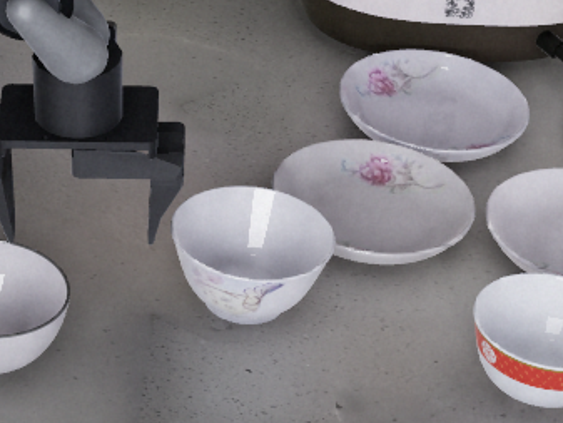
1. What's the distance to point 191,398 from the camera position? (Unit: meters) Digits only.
1.65
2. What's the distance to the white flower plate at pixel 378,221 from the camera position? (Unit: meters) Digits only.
1.84
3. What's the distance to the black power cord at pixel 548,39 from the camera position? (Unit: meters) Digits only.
2.04
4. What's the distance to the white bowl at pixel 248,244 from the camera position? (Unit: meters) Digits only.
1.77
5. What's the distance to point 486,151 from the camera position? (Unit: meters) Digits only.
1.90
